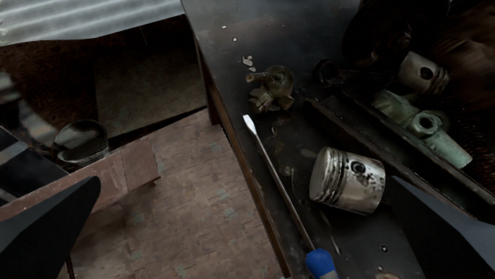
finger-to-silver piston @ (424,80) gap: 26.6 cm
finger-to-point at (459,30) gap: 29.8 cm
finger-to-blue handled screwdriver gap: 17.4 cm
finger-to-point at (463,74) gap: 28.8 cm
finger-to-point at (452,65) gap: 28.4 cm
